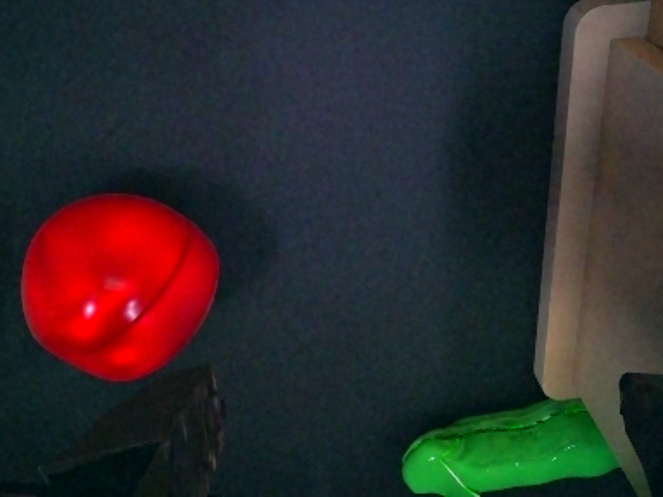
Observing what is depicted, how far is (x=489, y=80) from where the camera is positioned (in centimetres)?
25.3

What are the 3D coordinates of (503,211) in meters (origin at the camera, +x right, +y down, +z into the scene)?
(0.059, -0.013, 0.279)

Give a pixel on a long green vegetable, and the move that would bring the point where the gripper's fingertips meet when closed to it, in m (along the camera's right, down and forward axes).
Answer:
[460, 471], offset (0.033, 0.060, 0.165)

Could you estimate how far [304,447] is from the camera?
0.325 meters

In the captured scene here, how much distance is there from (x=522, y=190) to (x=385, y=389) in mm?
94

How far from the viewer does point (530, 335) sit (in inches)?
12.15

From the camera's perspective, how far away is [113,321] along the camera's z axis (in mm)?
216

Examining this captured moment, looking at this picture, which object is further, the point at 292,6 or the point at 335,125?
the point at 335,125

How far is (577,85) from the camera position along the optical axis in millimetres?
246

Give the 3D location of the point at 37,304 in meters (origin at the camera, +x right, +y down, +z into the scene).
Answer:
(-0.080, 0.015, 0.221)

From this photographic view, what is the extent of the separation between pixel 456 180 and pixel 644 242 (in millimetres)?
64

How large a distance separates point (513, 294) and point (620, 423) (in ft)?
0.190

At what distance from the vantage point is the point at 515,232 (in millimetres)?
284

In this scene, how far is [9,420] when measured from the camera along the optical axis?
300 mm

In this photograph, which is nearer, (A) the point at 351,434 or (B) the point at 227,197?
(B) the point at 227,197

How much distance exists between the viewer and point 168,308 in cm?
22.2

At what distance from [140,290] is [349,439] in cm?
13.9

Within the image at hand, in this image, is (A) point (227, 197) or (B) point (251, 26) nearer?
(B) point (251, 26)
